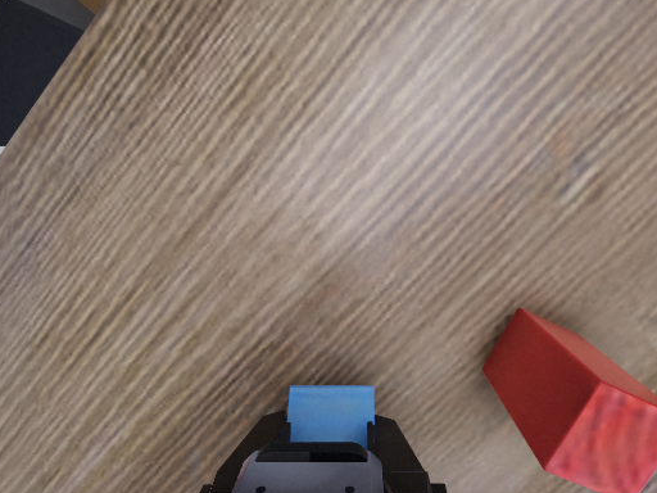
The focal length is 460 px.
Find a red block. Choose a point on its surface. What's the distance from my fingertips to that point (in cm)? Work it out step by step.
Where the fingertips would meet: pixel (332, 440), depth ≈ 16.1 cm
Red block: pixel (616, 415), depth ≈ 11.7 cm
Ahead = object depth - fingertip depth = 11.7 - 16.1 = -4.4 cm
Right of the fingertips ≈ 7.6 cm
Down from the fingertips ≈ -2.3 cm
Total distance = √(ahead² + right² + down²) = √((-4.4)² + 7.6² + (-2.3)²) = 9.1 cm
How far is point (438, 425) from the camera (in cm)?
18.4
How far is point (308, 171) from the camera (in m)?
0.157
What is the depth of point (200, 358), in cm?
17.3
